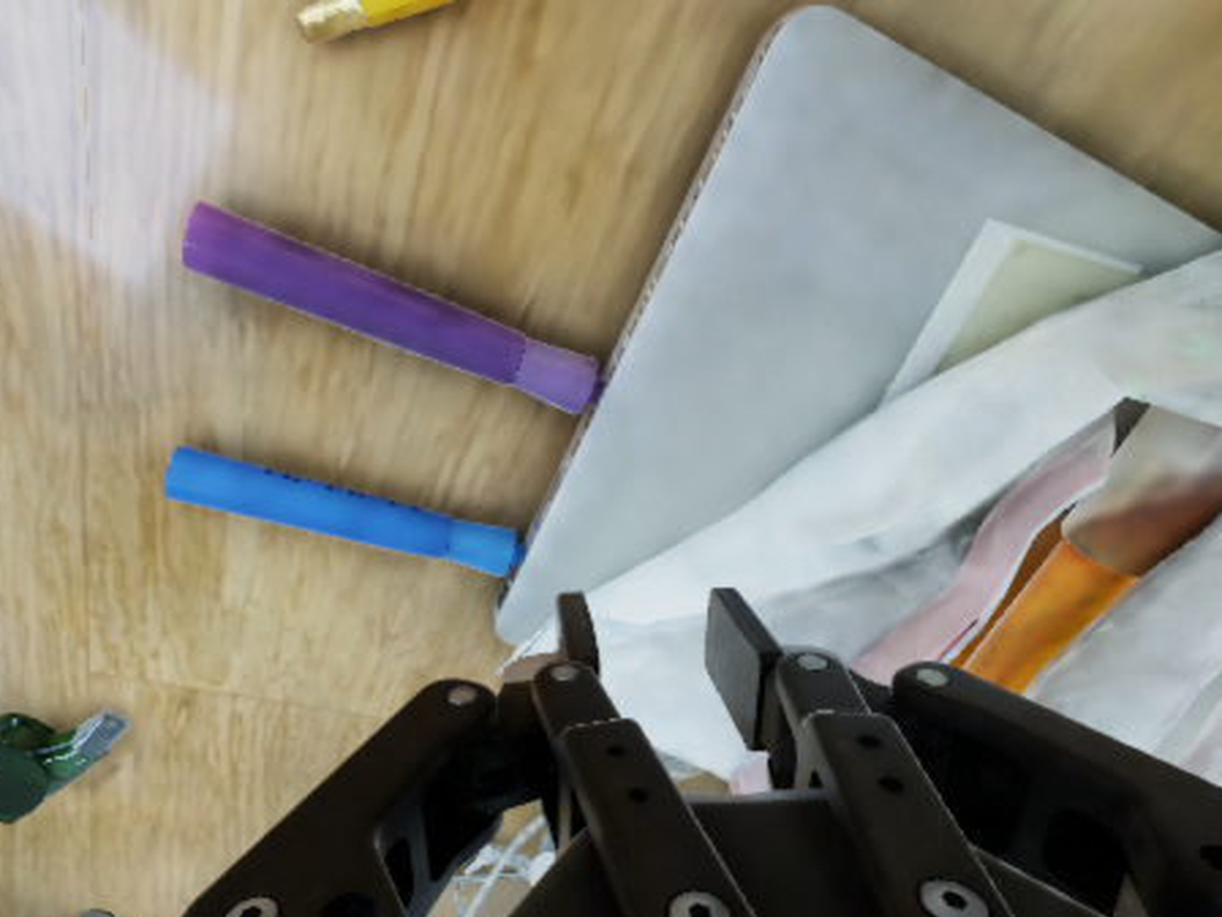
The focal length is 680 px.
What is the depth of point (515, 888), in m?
0.444
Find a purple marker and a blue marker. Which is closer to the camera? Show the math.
Purple marker: at (333, 295), depth ≈ 18.3 cm
Blue marker: at (330, 515), depth ≈ 22.8 cm
Comparison: 18.3 < 22.8
Closer: purple marker
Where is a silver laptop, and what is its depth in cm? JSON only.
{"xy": [774, 281], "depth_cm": 19.1}
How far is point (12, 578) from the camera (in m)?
0.255
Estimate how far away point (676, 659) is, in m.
0.258
